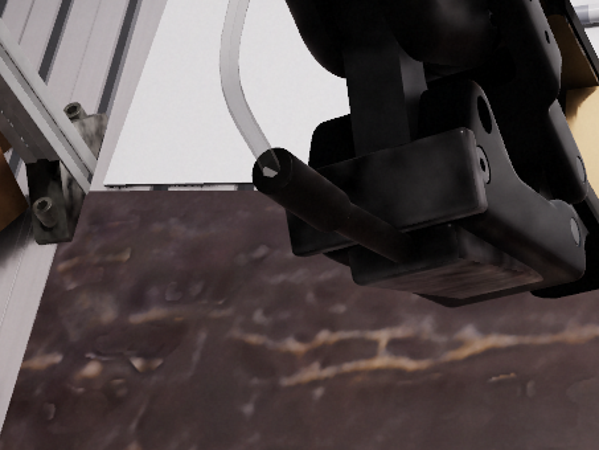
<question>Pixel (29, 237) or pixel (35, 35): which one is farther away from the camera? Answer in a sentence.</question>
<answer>Out of pixel (29, 237) and pixel (35, 35), the one further from the camera is pixel (35, 35).</answer>
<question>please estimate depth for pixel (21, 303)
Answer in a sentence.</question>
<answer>The picture puts pixel (21, 303) at a depth of 565 mm.</answer>
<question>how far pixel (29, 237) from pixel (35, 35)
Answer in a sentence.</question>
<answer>The distance separating pixel (29, 237) and pixel (35, 35) is roughly 144 mm.</answer>
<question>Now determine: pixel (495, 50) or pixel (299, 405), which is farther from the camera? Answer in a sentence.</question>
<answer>Seen from the camera, of pixel (495, 50) and pixel (299, 405) the further one is pixel (299, 405).</answer>
